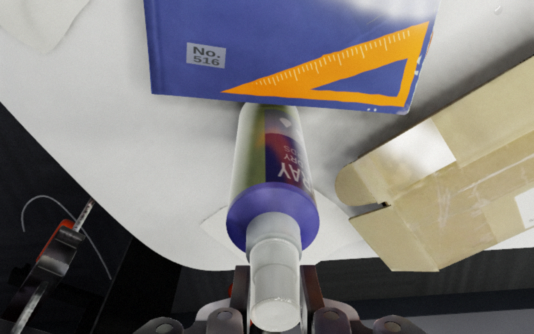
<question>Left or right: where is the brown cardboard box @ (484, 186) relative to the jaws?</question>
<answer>right</answer>
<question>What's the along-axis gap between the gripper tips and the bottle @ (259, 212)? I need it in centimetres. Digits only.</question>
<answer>2.7</answer>
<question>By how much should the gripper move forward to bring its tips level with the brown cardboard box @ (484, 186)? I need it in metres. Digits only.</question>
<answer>0.116</answer>
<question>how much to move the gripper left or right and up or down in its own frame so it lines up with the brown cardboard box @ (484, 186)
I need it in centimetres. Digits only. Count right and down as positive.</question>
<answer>15.8, -1.8</answer>
